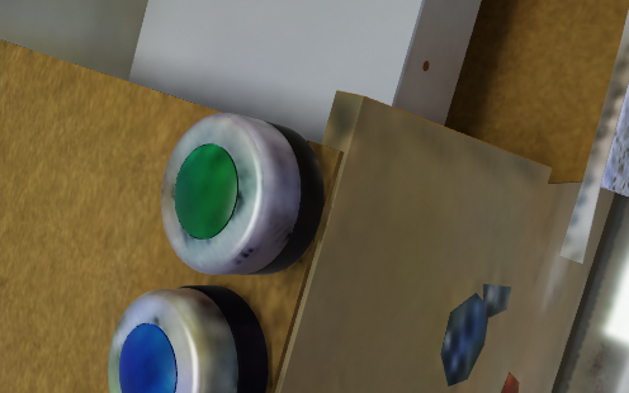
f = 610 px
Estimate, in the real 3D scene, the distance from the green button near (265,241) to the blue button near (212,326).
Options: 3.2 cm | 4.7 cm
4.7 cm
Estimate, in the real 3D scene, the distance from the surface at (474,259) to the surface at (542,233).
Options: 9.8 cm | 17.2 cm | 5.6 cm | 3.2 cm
9.8 cm
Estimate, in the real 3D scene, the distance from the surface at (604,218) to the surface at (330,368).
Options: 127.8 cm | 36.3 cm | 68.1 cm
36.3 cm
